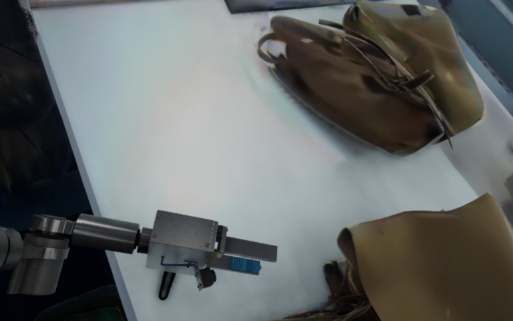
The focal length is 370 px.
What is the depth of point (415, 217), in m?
0.653
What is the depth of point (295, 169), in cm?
81.7
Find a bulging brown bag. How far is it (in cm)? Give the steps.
Pixel: (353, 101)
Edges: (263, 34), (447, 132)
Span in the image = sqrt((447 - 263)**2 + (132 - 34)**2) = 208 px
Physical span ~ 48.3 cm
Depth = focal length * physical span / span in the image = 370 * 48.3 / 208 = 85.9 cm
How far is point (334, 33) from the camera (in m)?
0.886
